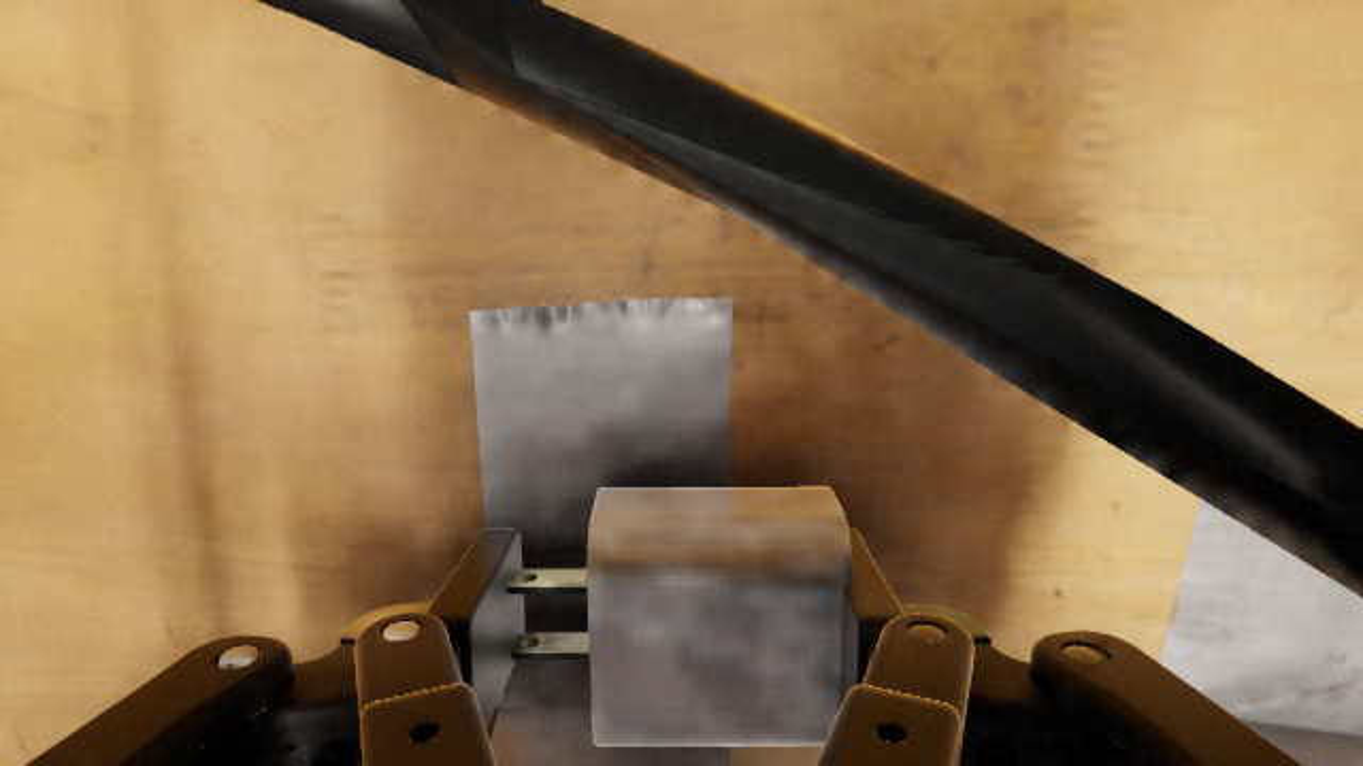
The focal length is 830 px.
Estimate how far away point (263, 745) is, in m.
0.102
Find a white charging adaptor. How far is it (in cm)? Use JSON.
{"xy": [684, 611], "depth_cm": 13.1}
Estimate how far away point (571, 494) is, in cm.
15.9
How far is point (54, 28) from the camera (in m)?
0.137
